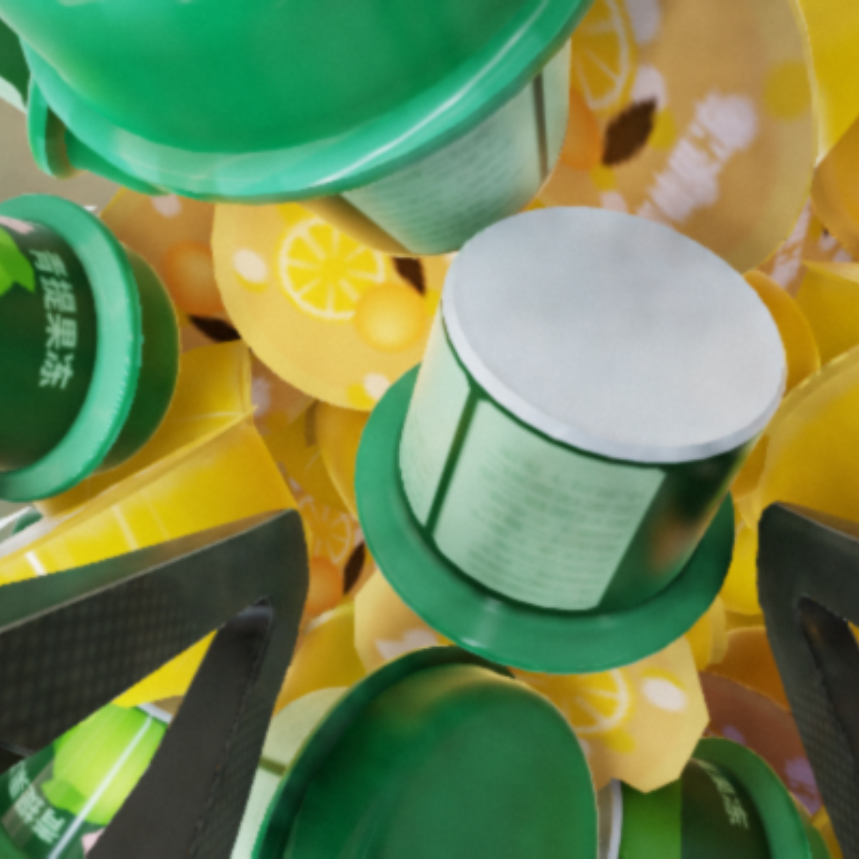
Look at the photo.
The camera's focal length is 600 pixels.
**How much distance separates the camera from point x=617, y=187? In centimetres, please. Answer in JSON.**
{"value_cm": 9.8}

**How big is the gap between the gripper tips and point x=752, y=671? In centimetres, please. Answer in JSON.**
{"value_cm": 9.3}

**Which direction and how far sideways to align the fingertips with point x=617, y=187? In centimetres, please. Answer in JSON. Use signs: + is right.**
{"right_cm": 1.4}

